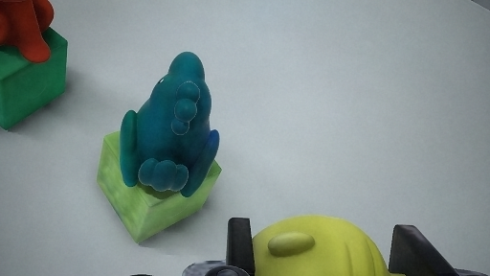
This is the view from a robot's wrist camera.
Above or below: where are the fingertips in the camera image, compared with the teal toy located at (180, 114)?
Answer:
below
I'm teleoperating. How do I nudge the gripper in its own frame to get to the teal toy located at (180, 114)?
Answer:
5.4 cm left, 2.9 cm up and 8.6 cm forward
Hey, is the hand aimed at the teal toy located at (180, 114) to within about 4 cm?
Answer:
nope
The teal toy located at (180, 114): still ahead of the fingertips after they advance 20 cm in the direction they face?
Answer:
nope
